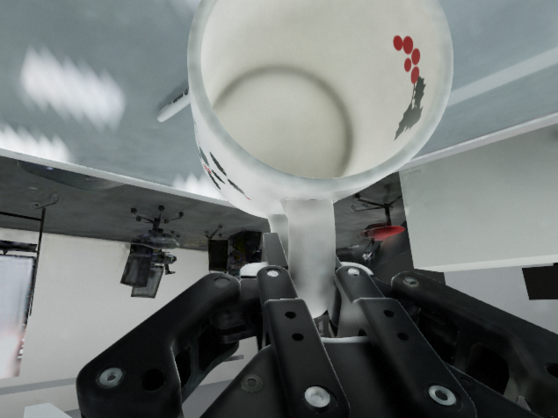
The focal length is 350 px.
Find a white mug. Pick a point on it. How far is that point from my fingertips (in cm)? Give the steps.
Where the fingertips would meet: pixel (291, 251), depth ≈ 17.0 cm
White mug: pixel (306, 40), depth ≈ 18.0 cm
Ahead = object depth - fingertip depth = 18.0 - 17.0 = 1.0 cm
Right of the fingertips ≈ 1.0 cm
Down from the fingertips ≈ -10.8 cm
Distance = √(ahead² + right² + down²) = √(1.0² + 1.0² + (-10.8)²) = 10.9 cm
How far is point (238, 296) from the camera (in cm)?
11.7
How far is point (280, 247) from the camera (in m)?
0.15
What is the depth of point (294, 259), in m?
0.12
